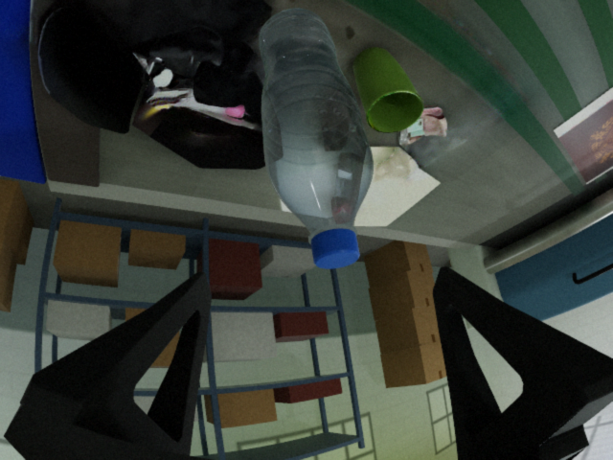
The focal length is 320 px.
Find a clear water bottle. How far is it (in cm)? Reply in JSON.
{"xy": [317, 184], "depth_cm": 20.0}
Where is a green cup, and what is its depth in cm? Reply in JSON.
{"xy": [387, 106], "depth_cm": 38.6}
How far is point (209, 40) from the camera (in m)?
0.302
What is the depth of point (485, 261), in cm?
117.2
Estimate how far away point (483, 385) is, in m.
0.088
